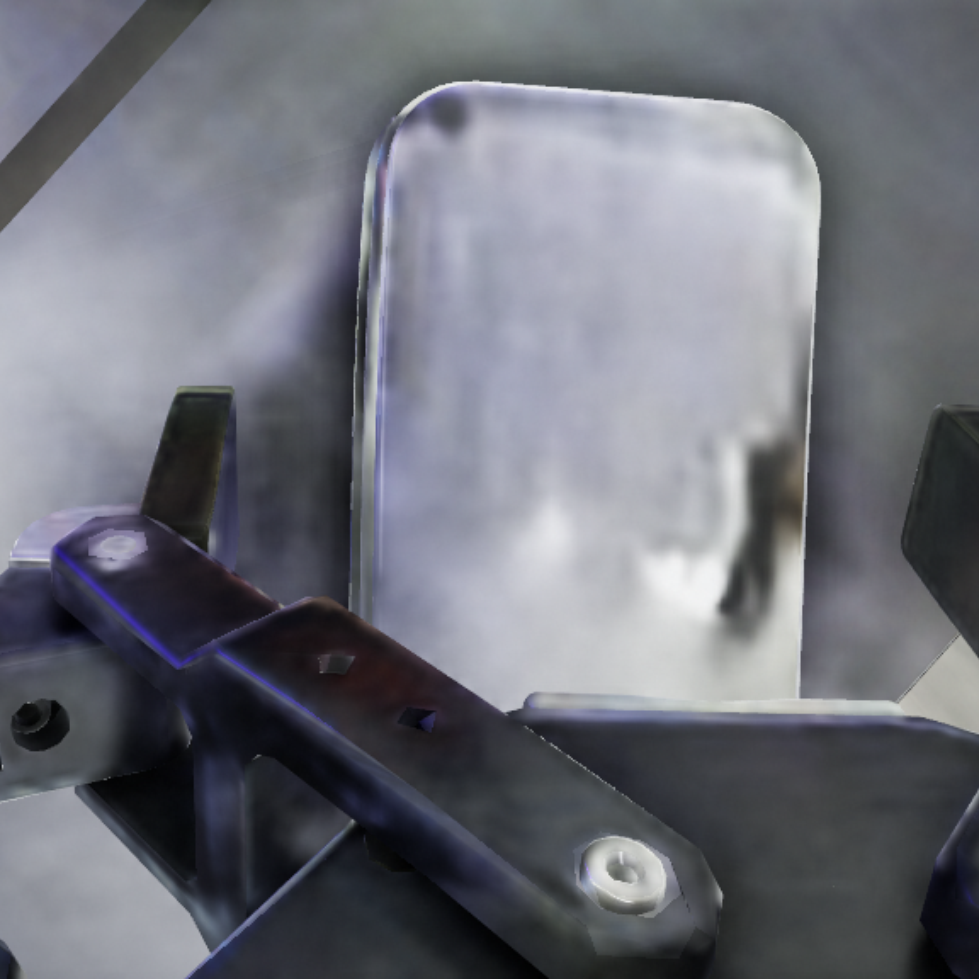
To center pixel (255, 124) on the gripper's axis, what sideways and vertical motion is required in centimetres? 4.2 centimeters to the left, then 3.2 centimeters up.
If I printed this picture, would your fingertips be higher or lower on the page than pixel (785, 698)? Higher.
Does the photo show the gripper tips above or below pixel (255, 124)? Below.
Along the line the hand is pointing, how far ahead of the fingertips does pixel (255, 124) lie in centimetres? About 3.1 centimeters.
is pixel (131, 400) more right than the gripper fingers No.
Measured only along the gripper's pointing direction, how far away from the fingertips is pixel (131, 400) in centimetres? About 1.3 centimeters.
